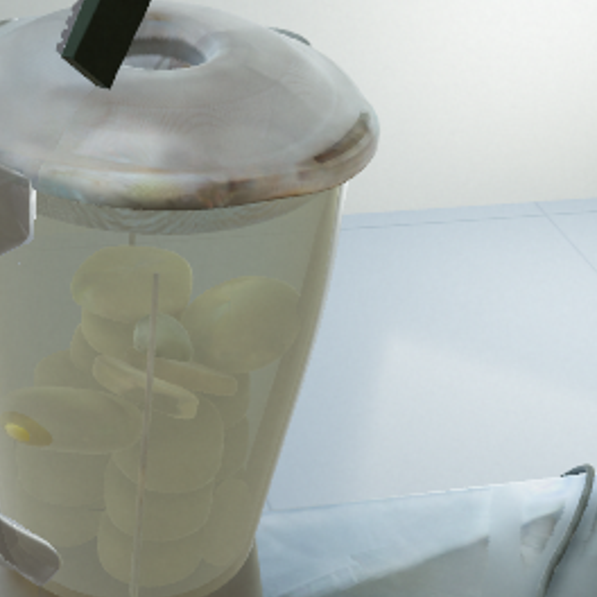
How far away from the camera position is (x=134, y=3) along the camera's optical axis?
0.43 metres

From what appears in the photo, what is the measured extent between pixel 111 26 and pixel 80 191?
0.172ft

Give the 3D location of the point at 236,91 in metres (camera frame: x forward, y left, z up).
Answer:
(0.469, 0.020, 0.067)

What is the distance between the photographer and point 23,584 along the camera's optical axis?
0.58 m

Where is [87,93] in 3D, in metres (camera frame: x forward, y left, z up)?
(0.458, 0.067, 0.065)

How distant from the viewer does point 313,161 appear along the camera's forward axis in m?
0.46

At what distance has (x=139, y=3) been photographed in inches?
16.90

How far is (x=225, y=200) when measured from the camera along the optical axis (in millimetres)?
448

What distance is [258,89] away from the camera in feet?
1.55

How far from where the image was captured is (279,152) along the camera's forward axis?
1.516 ft

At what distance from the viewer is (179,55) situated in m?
0.51

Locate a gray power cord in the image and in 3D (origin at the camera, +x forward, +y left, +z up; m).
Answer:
[550,573], at (0.912, -0.152, -0.167)

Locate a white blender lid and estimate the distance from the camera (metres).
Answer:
[204, 82], 0.469 metres

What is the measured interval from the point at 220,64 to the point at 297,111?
0.03 metres

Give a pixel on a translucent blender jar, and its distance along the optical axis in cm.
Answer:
[177, 408], 49.4 cm
